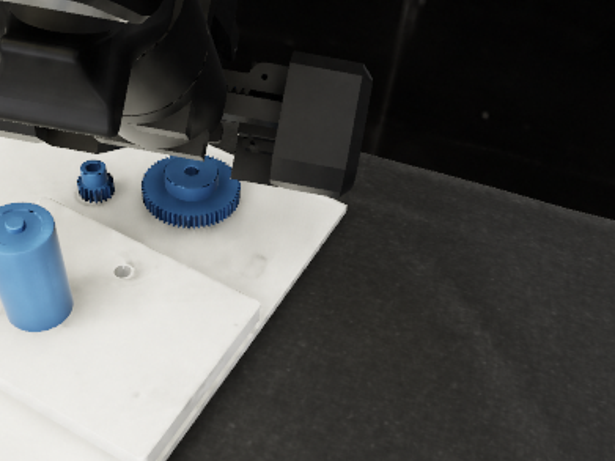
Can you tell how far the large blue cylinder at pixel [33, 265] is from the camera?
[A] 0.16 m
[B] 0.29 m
B

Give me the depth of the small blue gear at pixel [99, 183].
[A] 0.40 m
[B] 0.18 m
A

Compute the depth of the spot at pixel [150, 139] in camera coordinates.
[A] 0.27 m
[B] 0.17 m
A

